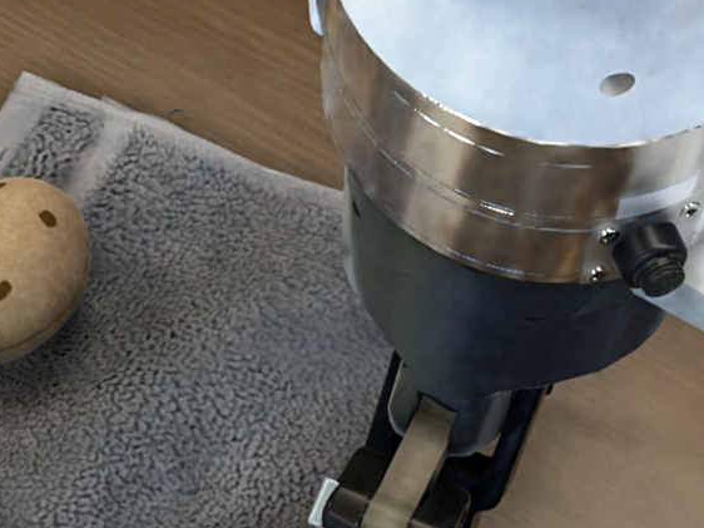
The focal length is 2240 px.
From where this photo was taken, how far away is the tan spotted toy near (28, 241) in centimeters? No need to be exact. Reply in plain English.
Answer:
The camera is 58 cm from the tan spotted toy near (28, 241).
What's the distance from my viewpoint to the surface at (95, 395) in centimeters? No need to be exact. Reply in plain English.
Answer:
59 cm from the camera.
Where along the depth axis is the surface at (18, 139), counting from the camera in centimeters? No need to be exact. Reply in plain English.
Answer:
Around 64 cm.
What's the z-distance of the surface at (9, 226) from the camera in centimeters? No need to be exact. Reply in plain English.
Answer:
Around 58 cm.
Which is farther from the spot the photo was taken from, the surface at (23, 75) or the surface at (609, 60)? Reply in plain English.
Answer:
I'd go with the surface at (23, 75).
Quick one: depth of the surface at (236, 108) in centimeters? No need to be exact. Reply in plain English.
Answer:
Close to 67 cm.
